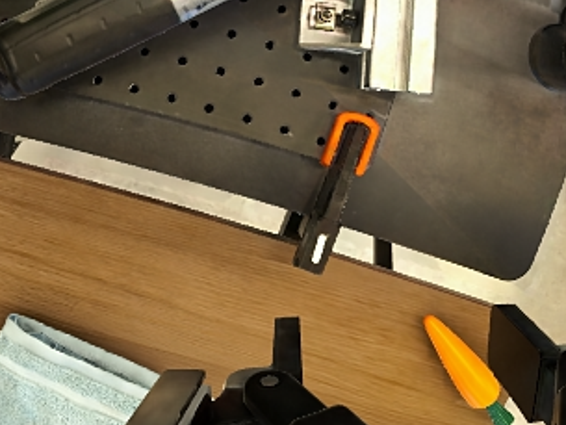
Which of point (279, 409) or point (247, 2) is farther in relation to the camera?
point (247, 2)

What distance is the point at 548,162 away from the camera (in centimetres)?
39.0

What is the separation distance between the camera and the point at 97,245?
37.9cm

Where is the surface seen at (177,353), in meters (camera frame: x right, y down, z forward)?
(-0.081, 0.106, 0.401)

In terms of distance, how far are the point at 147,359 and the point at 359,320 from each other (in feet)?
0.540

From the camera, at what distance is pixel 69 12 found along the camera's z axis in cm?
28.6

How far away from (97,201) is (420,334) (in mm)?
264

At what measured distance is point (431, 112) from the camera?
0.377 meters

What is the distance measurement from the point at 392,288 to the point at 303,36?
0.638ft

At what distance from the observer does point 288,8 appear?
1.126ft

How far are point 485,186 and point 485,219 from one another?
2.5cm

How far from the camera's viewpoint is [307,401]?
106 millimetres

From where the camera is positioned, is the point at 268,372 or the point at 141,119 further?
the point at 141,119

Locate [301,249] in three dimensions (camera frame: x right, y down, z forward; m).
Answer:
(0.012, 0.024, 0.353)

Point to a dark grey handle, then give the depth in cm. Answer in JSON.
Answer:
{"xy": [99, 8], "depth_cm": 28.6}

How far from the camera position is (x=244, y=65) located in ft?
1.142

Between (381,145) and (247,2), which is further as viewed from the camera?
(381,145)

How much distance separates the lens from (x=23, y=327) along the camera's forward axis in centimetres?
37.3

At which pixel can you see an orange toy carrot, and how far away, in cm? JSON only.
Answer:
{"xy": [466, 366], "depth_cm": 39.6}
